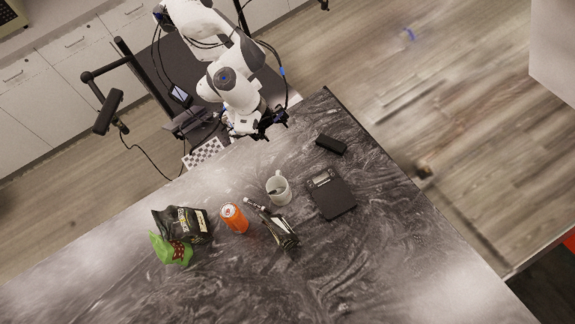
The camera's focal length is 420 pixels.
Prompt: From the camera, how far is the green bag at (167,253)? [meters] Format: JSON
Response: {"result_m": 1.34}

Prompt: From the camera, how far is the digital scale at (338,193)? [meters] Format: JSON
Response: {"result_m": 1.51}

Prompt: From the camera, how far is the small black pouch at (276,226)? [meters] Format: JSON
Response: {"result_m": 1.38}

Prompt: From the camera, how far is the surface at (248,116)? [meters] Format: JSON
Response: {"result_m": 1.23}

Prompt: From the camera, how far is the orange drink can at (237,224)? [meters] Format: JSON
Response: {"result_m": 1.45}

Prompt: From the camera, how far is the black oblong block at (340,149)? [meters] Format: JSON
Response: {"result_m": 1.59}

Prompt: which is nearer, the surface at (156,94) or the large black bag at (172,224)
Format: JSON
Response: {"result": "large black bag at (172,224)"}

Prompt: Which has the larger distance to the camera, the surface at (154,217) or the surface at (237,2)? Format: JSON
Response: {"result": "surface at (237,2)"}

